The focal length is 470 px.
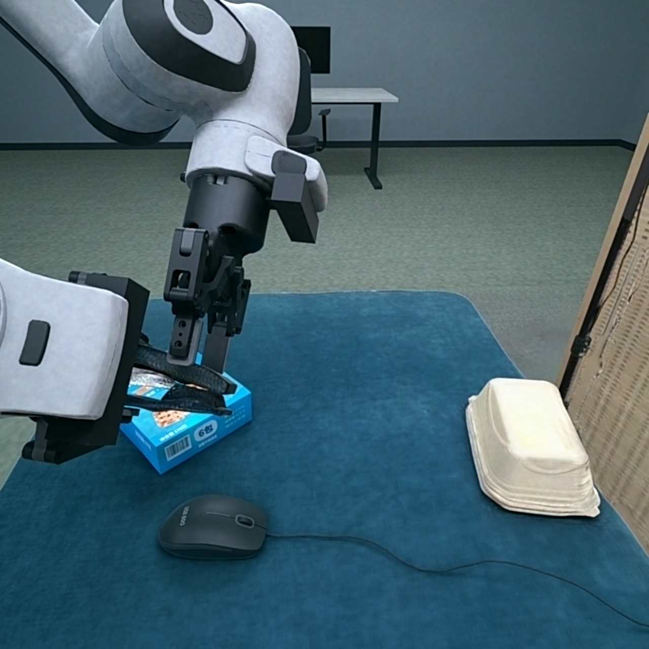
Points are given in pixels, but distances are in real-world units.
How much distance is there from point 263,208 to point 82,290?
0.735 feet

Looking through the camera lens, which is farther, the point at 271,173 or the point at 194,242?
the point at 271,173

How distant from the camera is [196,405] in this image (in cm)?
38.8

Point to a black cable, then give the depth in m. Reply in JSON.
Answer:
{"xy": [360, 538], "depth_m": 0.479}

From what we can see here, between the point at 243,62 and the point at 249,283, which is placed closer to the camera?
the point at 243,62

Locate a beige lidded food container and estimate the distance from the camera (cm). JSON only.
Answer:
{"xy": [534, 453], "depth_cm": 50.8}

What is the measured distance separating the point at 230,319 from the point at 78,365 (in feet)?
0.750

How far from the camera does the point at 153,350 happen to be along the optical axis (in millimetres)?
403

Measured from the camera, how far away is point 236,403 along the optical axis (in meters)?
0.605

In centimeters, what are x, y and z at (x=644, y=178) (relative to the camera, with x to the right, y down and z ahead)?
(57.9, -26.4, 85.5)

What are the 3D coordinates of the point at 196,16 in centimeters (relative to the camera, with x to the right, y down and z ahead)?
(-10.0, -24.2, 37.1)

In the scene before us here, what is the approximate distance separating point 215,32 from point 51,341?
29.2cm

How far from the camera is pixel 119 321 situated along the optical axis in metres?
0.238

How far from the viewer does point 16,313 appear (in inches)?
8.78

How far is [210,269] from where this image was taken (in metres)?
0.397

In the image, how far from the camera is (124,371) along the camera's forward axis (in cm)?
26.4

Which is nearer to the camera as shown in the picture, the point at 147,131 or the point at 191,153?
the point at 191,153

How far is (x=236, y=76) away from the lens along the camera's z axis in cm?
39.7

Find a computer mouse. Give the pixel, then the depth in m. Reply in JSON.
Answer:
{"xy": [216, 537], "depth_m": 0.458}

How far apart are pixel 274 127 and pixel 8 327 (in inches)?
11.60
